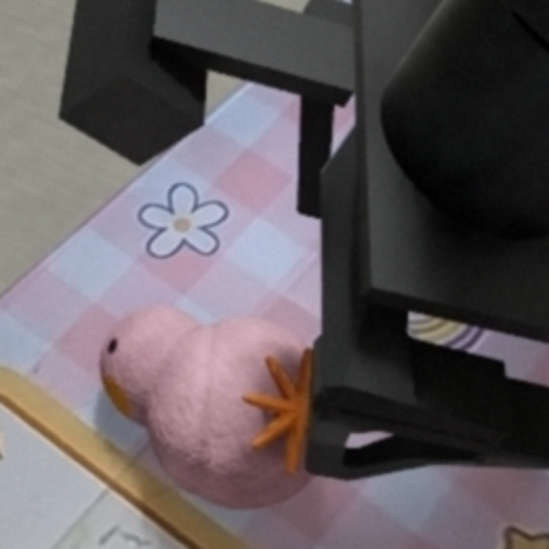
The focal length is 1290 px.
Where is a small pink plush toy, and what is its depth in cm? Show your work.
Location: (192, 413)
Edges: (206, 323), (206, 500)
Apparent size = 500 - 323 = 177 px
Real size ≈ 6.1 cm
Distance = focal length · real size / apparent size = 1290 · 6.1 / 177 = 44.5 cm
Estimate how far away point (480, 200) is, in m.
0.294
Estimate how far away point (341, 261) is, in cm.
30.9
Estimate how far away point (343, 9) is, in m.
0.374
